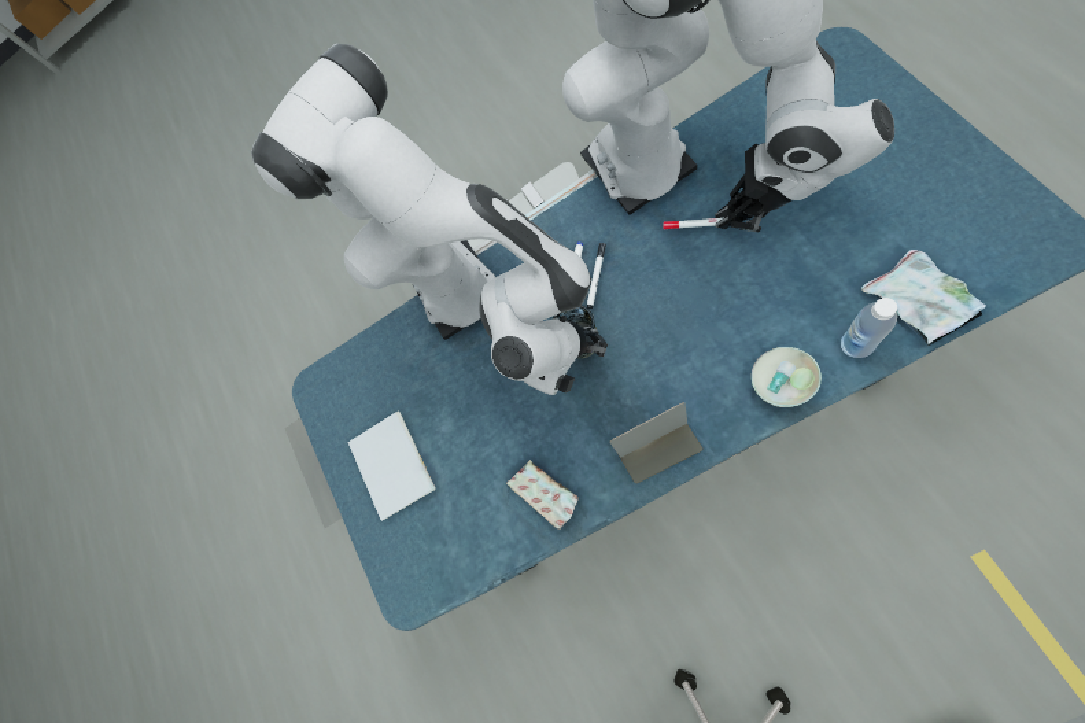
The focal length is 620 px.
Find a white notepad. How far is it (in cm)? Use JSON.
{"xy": [388, 452], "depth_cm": 143.7}
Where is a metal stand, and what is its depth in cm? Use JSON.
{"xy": [646, 454], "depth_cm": 123.7}
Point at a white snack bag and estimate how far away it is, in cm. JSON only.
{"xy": [932, 290], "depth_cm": 110.5}
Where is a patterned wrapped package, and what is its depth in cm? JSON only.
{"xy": [534, 491], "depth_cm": 126.9}
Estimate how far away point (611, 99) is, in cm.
105.6
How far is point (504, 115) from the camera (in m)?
2.465
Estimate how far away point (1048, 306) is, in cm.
167.8
